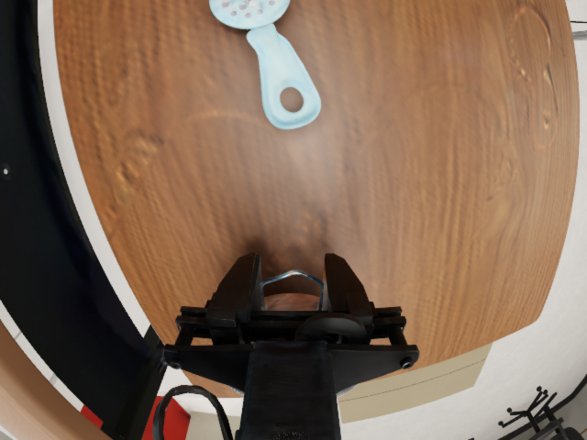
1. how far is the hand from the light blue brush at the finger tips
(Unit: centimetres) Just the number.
11.9
